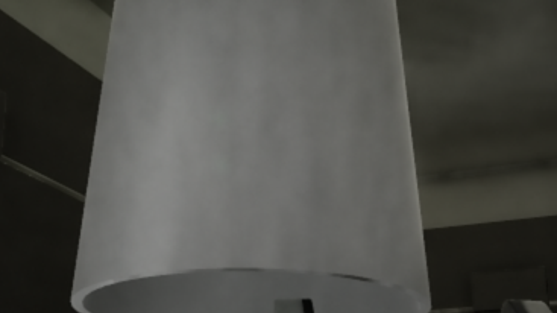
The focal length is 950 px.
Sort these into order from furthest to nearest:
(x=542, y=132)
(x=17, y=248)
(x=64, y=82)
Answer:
(x=542, y=132) → (x=64, y=82) → (x=17, y=248)

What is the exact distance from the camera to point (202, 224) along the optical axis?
149 millimetres

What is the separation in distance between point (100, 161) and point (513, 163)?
0.262 m

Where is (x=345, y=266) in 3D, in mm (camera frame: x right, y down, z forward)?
(11, 17, 150)

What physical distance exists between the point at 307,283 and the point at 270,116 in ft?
0.200

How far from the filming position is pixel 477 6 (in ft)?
0.904

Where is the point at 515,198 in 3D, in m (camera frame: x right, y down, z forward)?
(0.098, 0.017, 0.395)

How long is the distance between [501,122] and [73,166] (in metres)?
0.173

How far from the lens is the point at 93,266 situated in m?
0.159

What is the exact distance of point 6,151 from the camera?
0.226 metres

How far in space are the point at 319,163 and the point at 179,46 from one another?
3.2 cm

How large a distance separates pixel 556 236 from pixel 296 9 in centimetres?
25.0

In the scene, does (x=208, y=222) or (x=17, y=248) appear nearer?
(x=208, y=222)

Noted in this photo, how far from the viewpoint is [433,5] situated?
0.275 meters

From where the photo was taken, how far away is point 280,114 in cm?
15.7

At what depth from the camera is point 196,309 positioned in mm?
205

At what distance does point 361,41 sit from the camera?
170 millimetres

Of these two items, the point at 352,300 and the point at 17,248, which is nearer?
the point at 352,300

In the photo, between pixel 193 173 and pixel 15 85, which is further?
pixel 15 85

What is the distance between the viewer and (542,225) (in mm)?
387

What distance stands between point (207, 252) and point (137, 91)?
0.035 m

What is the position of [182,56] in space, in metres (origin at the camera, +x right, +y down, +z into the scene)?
(-0.016, -0.017, 0.163)

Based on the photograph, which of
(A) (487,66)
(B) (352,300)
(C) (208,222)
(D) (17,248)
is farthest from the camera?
(A) (487,66)
